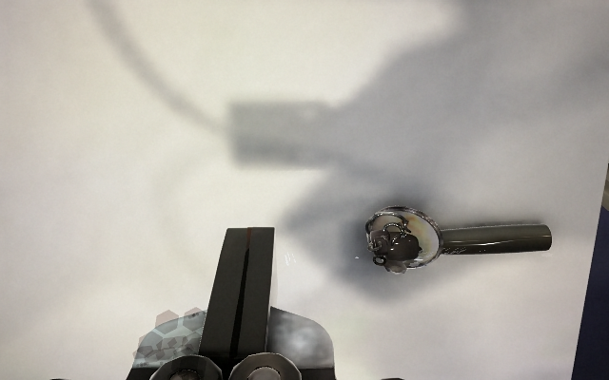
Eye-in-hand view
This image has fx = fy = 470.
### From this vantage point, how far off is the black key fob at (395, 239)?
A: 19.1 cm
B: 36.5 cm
A

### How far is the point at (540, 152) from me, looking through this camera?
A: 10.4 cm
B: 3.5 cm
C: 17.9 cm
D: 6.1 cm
C

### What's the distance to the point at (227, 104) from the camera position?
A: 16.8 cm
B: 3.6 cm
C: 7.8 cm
A

